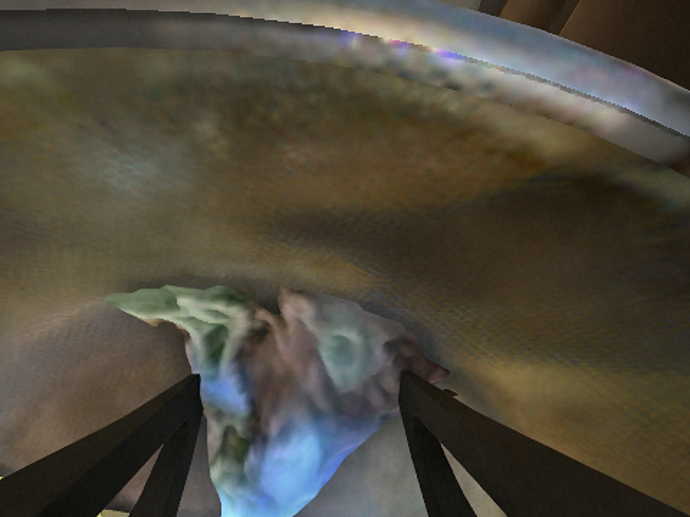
Looking at pixel column 444, row 431 and pixel column 279, row 346, the camera sits closer to pixel column 444, row 431.
Looking through the camera, pixel column 301, row 303 is about 9.0 cm away.
Comparing pixel column 282, row 263 and pixel column 485, row 503, the more distant object is pixel column 485, row 503.
From where the picture was taken, pixel column 355, row 326 is about 10.2 cm away.
The camera sees pixel column 419, row 236 at a depth of 7.2 cm.
Measured in 3D, the distance from pixel column 419, row 236 to pixel column 282, row 263 is 3.9 cm.
